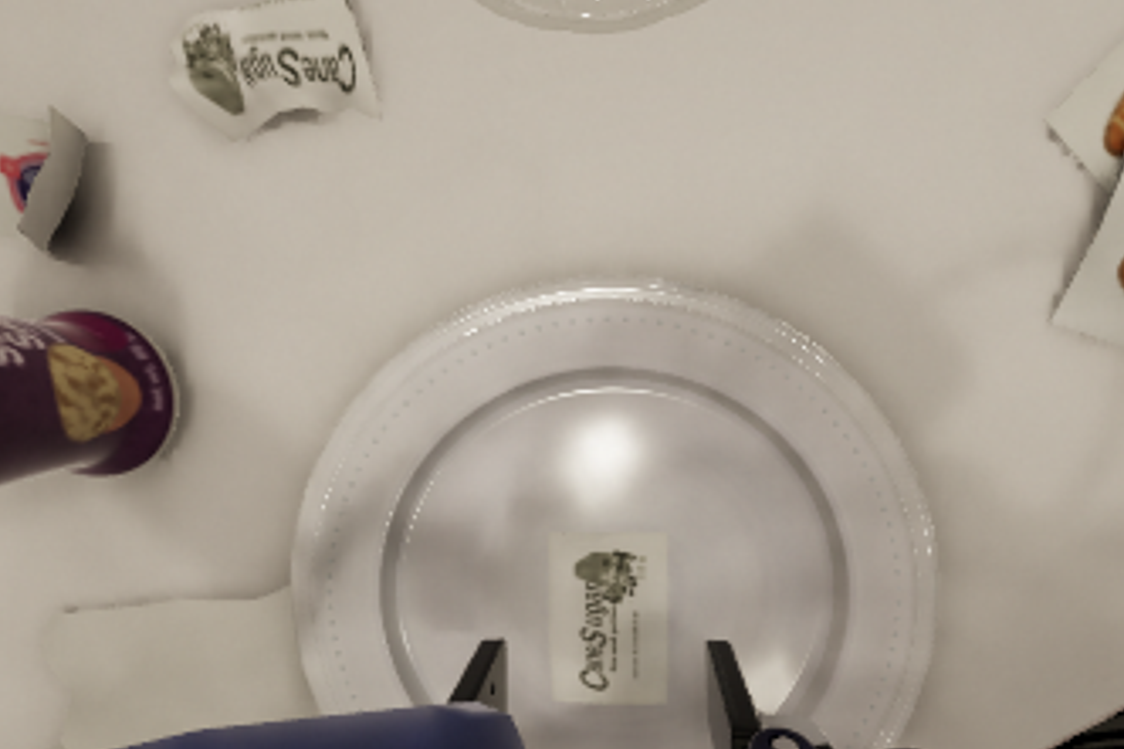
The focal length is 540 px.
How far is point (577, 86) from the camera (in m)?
0.151
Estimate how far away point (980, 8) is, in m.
0.148
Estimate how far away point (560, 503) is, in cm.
16.5
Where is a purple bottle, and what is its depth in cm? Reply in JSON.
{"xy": [8, 411], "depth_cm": 11.7}
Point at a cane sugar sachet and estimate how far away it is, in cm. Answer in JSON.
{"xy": [628, 638], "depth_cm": 16.7}
